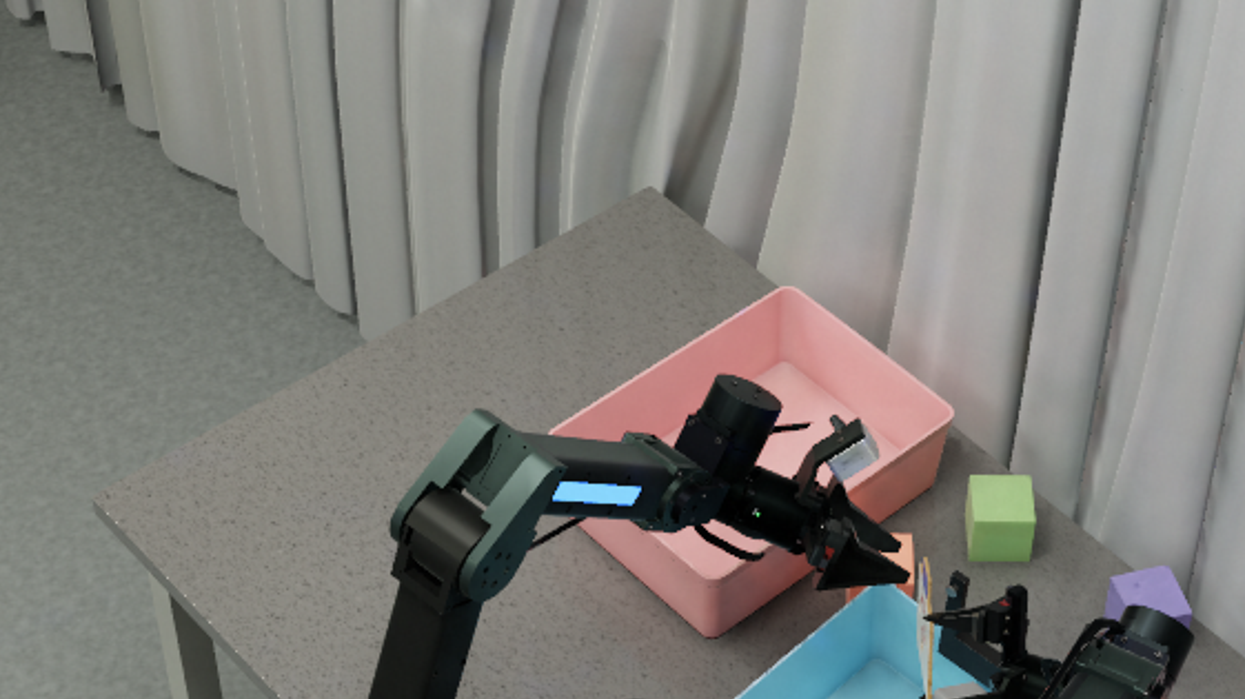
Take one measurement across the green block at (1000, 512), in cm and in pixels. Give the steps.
True span ≈ 8.4 cm
Edge pixels: (1000, 475), (1000, 560)
Apparent span = 560 − 475 = 85 px
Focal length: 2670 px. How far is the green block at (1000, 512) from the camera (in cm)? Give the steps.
Distance from the camera = focal length × true span / apparent span = 2670 × 8.4 / 85 = 263.9 cm
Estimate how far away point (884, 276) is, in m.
2.817
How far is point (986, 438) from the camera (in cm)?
274.1
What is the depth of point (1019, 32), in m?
2.395
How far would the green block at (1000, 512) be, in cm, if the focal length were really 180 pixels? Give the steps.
Distance from the camera = focal length × true span / apparent span = 180 × 8.4 / 85 = 17.8 cm
